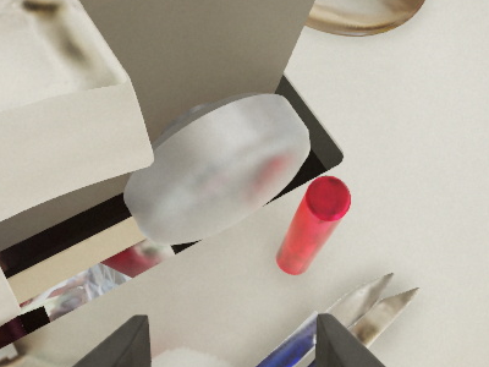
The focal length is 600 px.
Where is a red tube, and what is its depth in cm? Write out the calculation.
Position in the image: (309, 233)
Edges: (293, 216), (331, 235)
Span in pixels = √((331 - 293)² + (235 - 216)²) = 42 px
Real span ≈ 1.3 cm
Depth = focal length · real span / span in pixels = 600 · 1.3 / 42 = 18.6 cm
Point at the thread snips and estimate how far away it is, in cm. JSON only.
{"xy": [298, 344], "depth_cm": 20.4}
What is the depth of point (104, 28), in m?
0.152
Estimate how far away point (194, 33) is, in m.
0.178
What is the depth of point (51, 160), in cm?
11.8
